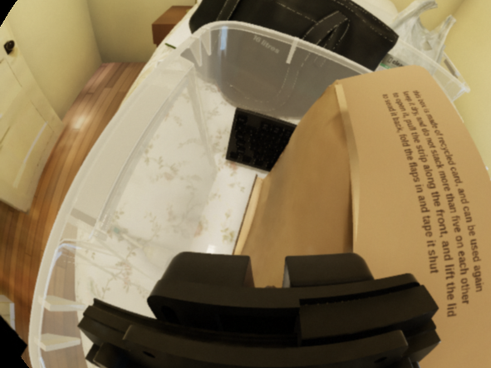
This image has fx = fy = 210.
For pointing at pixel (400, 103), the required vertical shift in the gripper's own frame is up.
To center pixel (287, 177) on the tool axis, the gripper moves 1.9 cm to the right and 4.7 cm up.
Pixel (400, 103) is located 18.3 cm from the end effector's fingertips.
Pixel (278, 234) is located 8.3 cm from the end effector's fingertips.
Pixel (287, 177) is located 13.4 cm from the end effector's fingertips.
